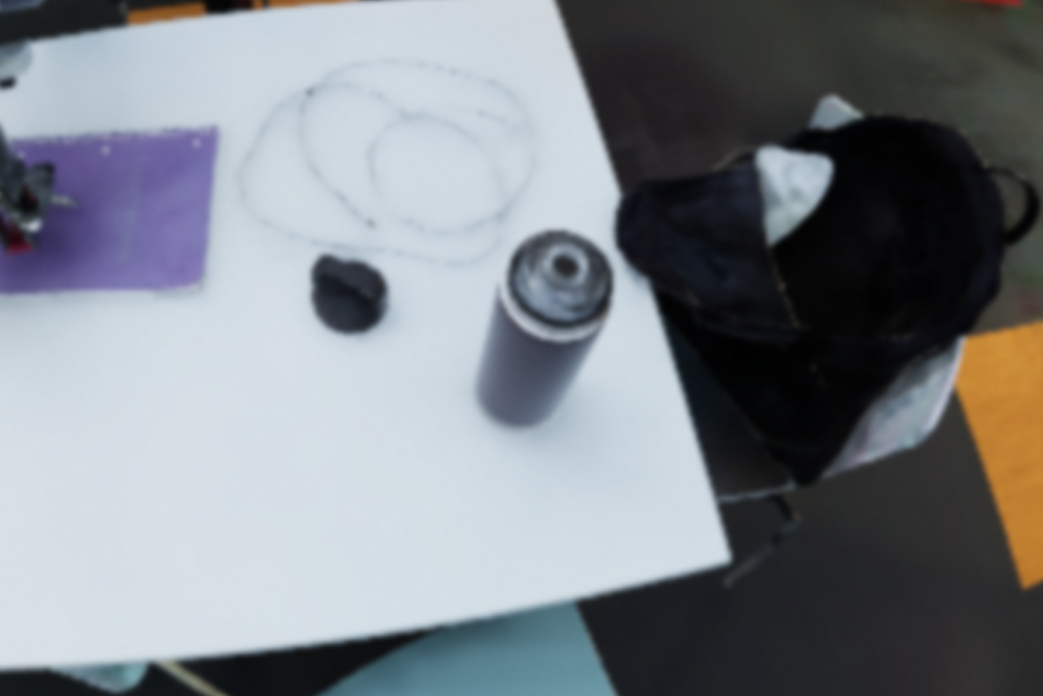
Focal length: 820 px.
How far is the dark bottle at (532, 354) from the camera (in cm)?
64.8
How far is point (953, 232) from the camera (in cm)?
83.8
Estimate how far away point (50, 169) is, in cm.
66.3
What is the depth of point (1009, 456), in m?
1.652
